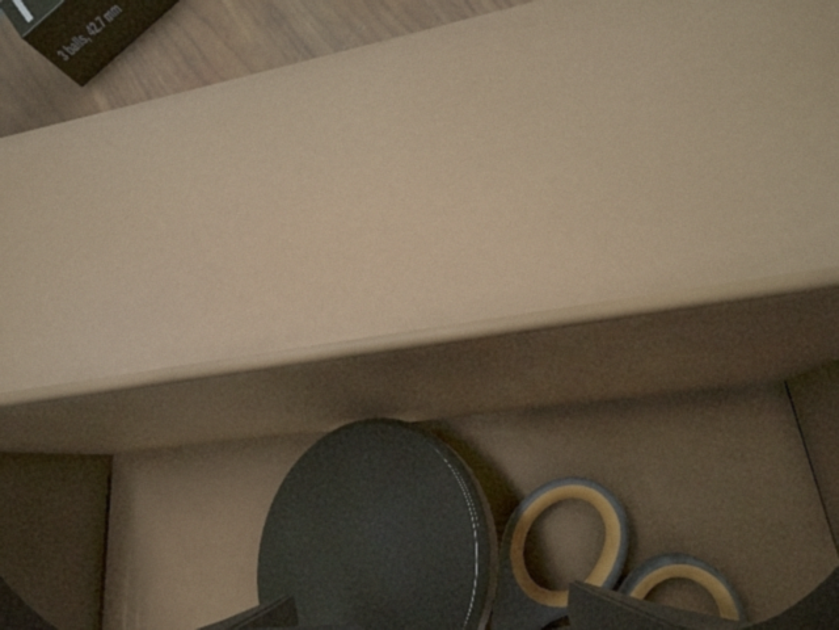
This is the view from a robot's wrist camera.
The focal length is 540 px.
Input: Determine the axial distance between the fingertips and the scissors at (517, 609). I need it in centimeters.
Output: 3.0 centimeters.
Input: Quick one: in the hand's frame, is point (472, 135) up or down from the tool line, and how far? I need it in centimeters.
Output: 11.8 centimeters up.
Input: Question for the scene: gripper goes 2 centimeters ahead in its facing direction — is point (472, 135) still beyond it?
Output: Yes.
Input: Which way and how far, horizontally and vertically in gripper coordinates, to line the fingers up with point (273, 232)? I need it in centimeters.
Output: 3.9 centimeters to the left and 9.6 centimeters up.
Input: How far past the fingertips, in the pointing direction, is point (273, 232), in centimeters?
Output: 2.5 centimeters.
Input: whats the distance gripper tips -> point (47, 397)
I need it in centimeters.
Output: 11.0 centimeters.
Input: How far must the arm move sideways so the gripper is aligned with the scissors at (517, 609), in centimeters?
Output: 3.2 centimeters to the right.
